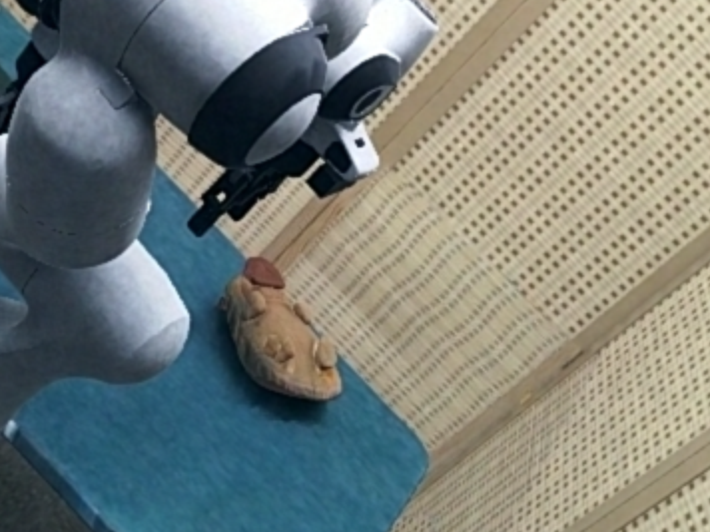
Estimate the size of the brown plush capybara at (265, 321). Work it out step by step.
True size: about 21.8 cm
Edge pixels: (235, 275), (316, 400)
Size in the image = sqrt((316 - 235)^2 + (400 - 275)^2) = 149 px
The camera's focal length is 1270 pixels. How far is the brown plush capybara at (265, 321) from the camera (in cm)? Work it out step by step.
Distance from the camera = focal length * true size / size in the image = 1270 * 21.8 / 149 = 185.8 cm
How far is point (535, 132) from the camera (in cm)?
210.0
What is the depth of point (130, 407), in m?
1.635
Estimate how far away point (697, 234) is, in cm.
204.2
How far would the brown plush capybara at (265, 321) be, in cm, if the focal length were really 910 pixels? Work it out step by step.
Distance from the camera = focal length * true size / size in the image = 910 * 21.8 / 149 = 133.1 cm
